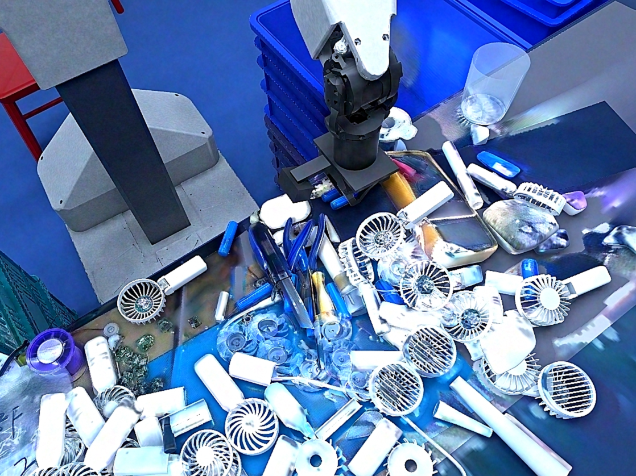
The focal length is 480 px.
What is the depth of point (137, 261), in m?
1.303
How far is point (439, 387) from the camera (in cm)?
57.5
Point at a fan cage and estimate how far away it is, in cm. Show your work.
Location: (564, 396)
Edges: (557, 361), (570, 418)
Size in the image = sqrt((570 - 557)^2 + (418 - 361)^2) = 58 px
Actual size ≈ 6.2 cm
Distance = focal length * actual size / size in the image = 480 * 6.2 / 58 = 51.3 cm
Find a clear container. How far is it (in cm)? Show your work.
Location: (508, 68)
Edges: (468, 71), (515, 94)
Size in the image = sqrt((515 - 468)^2 + (94 - 71)^2) = 52 px
Actual size ≈ 7.6 cm
Distance = focal length * actual size / size in the image = 480 * 7.6 / 52 = 70.2 cm
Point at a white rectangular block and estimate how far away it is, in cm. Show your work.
Location: (380, 443)
Edges: (356, 475), (394, 424)
Size in the image = sqrt((394 - 356)^2 + (475 - 424)^2) = 64 px
Actual size ≈ 7.1 cm
Distance = focal length * actual size / size in the image = 480 * 7.1 / 64 = 53.2 cm
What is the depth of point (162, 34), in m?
2.142
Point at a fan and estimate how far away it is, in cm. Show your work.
Location: (390, 388)
Edges: (386, 361), (403, 415)
Size in the image = sqrt((403 - 386)^2 + (415 - 361)^2) = 57 px
Actual size ≈ 6.1 cm
Distance = focal length * actual size / size in the image = 480 * 6.1 / 57 = 51.4 cm
